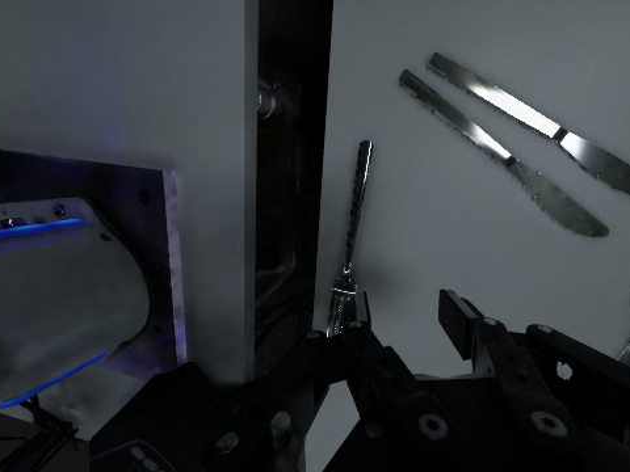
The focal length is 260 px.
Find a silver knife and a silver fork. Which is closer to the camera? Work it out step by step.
Silver knife: at (565, 210), depth ≈ 21.8 cm
Silver fork: at (348, 291), depth ≈ 27.6 cm
Compare the depths: 21.8 < 27.6
Closer to the camera: silver knife
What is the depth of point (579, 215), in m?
0.217
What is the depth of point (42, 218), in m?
0.261
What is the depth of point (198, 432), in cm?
27.6
